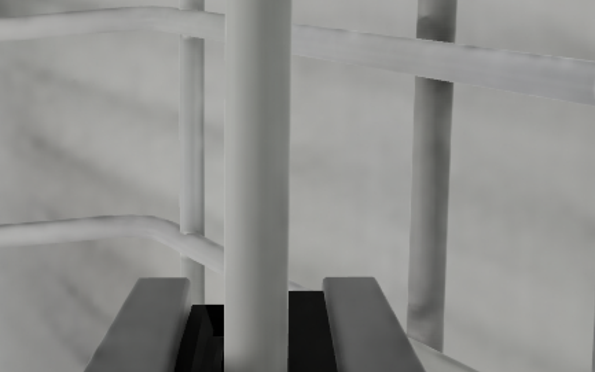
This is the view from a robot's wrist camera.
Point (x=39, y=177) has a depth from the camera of 42.9 centimeters.
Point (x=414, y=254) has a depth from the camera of 10.9 centimeters.
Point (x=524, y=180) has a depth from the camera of 19.3 centimeters.
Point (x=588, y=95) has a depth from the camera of 7.8 centimeters.
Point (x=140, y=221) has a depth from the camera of 14.7 centimeters.
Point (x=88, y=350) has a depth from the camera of 42.4 centimeters.
